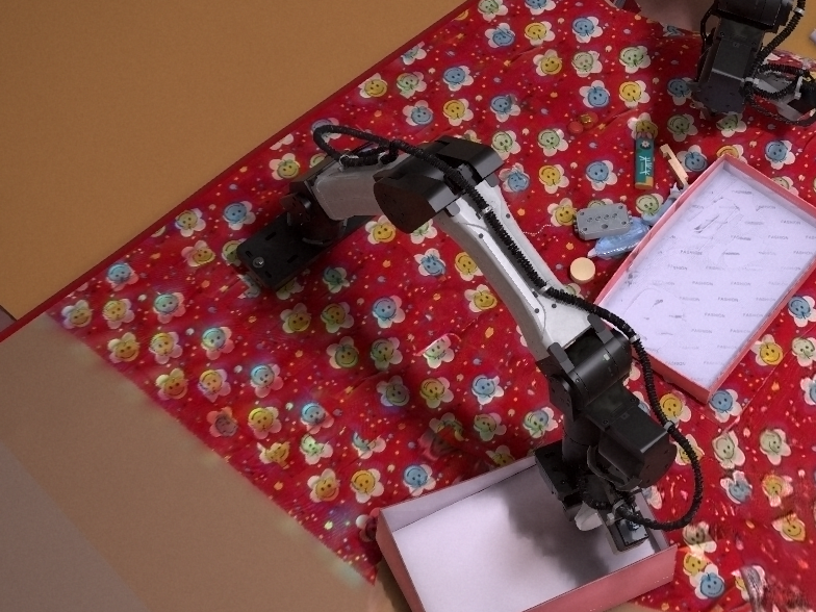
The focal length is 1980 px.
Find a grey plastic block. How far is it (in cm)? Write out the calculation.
Pixel: (592, 222)
Opposite edges: (574, 226), (631, 216)
Size in pixels = √((631 - 574)² + (226 - 216)²) = 58 px
Actual size ≈ 7.0 cm
Distance = focal length × actual size / size in pixels = 1980 × 7.0 / 58 = 239.0 cm
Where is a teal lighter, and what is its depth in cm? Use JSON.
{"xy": [643, 142], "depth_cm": 245.8}
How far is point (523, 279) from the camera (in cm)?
195.6
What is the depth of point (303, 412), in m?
2.274
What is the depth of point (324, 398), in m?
2.283
